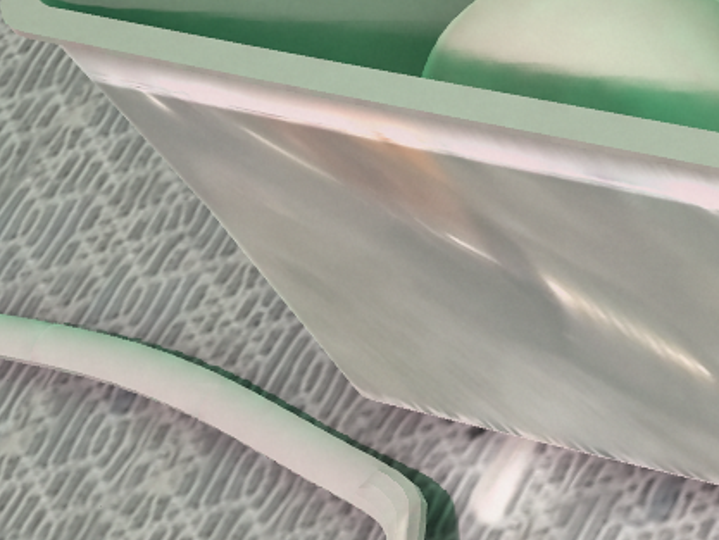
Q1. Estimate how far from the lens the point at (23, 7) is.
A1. Roughly 55.5 centimetres

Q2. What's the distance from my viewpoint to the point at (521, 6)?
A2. Roughly 57.1 centimetres

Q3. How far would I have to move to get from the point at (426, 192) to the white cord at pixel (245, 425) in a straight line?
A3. Roughly 8.5 centimetres

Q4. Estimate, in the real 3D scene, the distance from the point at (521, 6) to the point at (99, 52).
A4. Roughly 6.0 centimetres

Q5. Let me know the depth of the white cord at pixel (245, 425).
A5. Roughly 61.5 centimetres

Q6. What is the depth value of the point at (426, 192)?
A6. Roughly 53.9 centimetres

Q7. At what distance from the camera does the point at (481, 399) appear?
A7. Roughly 58.8 centimetres

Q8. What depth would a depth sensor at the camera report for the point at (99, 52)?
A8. Roughly 54.5 centimetres

